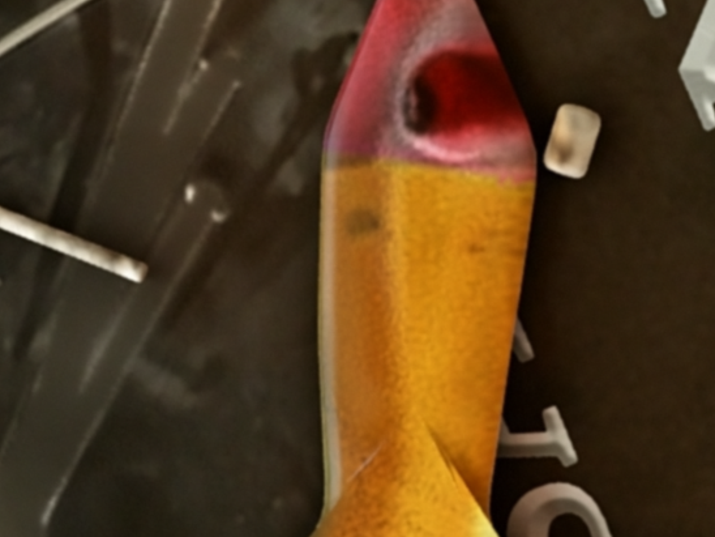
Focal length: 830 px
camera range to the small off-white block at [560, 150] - 0.14m.
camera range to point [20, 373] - 0.15m.
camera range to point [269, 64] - 0.15m.
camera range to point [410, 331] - 0.14m.
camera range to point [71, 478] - 0.16m.
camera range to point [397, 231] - 0.14m.
